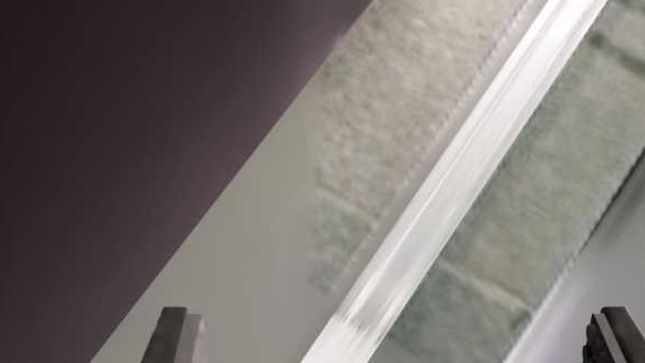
Prompt: So is the spot at (640, 353) further from the camera than 0.22 metres, would you say?
Response: no

Prompt: Please tell me the depth of the spot at (622, 312) as seen from the camera. No need to be exact.
Response: 0.16 metres

Prompt: dist the spot at (590, 341) to the spot at (172, 342)? No need to be exact.
Response: 0.08 metres

Prompt: Is it more than 0.2 metres from the camera to the spot at (602, 332)?
Response: no

Prompt: Please report the distance between the lens and the spot at (172, 342). No need to be exact.
Response: 0.15 metres

Prompt: depth from camera for the spot at (630, 331)
No need to be exact.
Response: 0.15 metres

Prompt: From the viewpoint of this shot, is the spot at (590, 341) under 0.1 metres away?
Response: no

Prompt: So how far away from us is the spot at (171, 331) in this picture? No need to be exact.
Response: 0.15 metres

